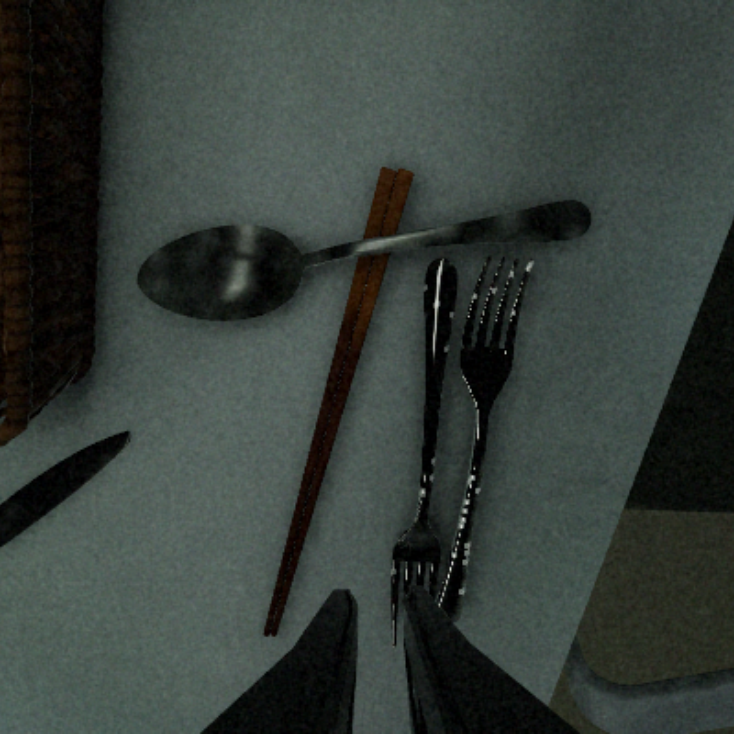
Input: Lateral shift needed to align the end effector with the brown wicker cutlery tray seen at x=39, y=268?
[a] right: 12.7 cm
[b] left: 12.7 cm
Output: b
Input: Along the gripper's forward direction, how far do the fingertips have left to the chopstick seen at x=344, y=334?
[a] 17.7 cm
[b] 11.1 cm
Output: b
Input: Is the gripper lined up with the silver spoon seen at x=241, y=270 to within 4.9 cm?
[a] Yes
[b] No
Output: b
Input: What forward distance along the gripper's pointing direction separates the fingertips from the silver fork seen at x=441, y=311?
[a] 11.0 cm
[b] 6.2 cm
Output: a
